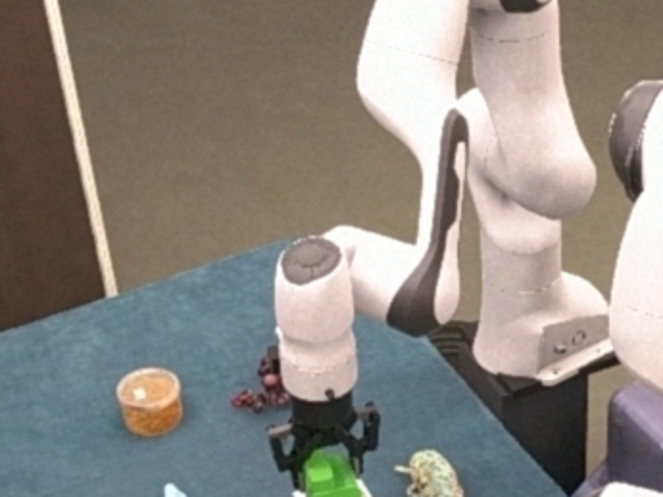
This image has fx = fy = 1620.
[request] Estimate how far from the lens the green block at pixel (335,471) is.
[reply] The camera is 196 centimeters from the green block at pixel (335,471).
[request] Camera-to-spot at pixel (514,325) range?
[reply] Estimated at 225 centimeters.
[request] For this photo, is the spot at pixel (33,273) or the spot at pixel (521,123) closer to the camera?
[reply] The spot at pixel (521,123) sits closer.
